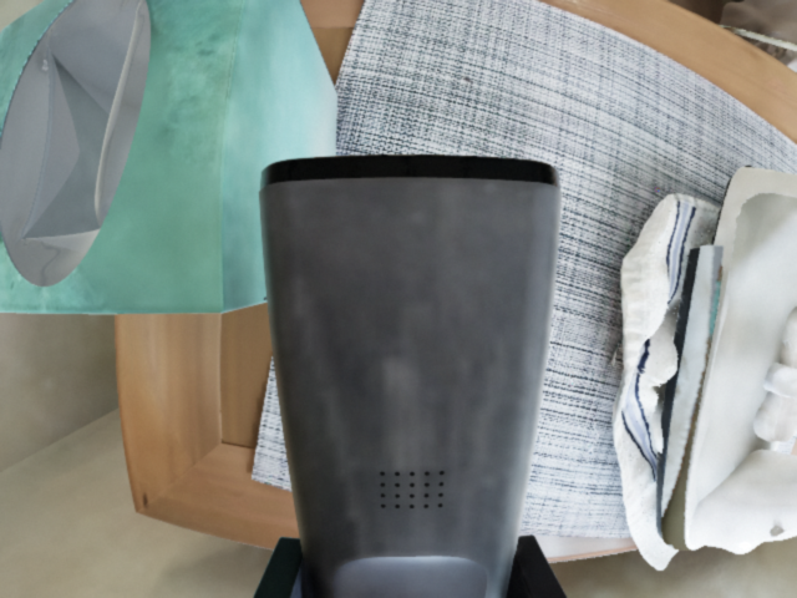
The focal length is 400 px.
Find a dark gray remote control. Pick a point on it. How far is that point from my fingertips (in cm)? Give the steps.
Where the fingertips would meet: at (408, 564), depth ≈ 8.3 cm
Dark gray remote control: at (370, 269), depth ≈ 5.9 cm
Ahead = object depth − fingertip depth = 5.9 − 8.3 = -2.4 cm
Right of the fingertips ≈ -0.7 cm
Down from the fingertips ≈ -7.0 cm
Total distance = √(ahead² + right² + down²) = √((-2.4)² + (-0.7)² + (-7.0)²) = 7.4 cm
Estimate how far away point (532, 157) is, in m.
0.201
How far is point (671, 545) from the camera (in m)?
0.183
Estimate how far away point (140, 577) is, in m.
0.227
